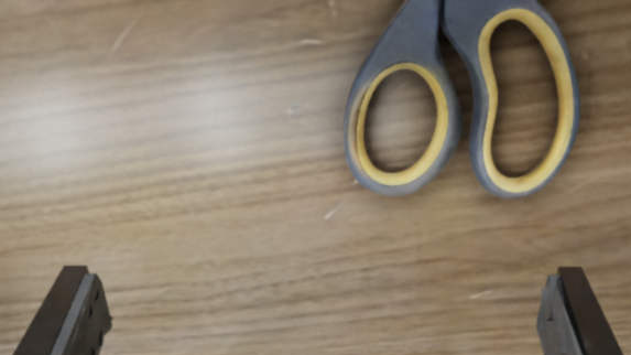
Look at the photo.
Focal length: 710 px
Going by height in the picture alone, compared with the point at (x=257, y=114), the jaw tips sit lower.
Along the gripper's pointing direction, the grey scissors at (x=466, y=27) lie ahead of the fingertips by 13 cm.
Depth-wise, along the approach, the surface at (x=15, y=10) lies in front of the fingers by 13 cm.
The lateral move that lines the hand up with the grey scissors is 4 cm to the right.
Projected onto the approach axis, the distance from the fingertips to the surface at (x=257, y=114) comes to 13 cm.
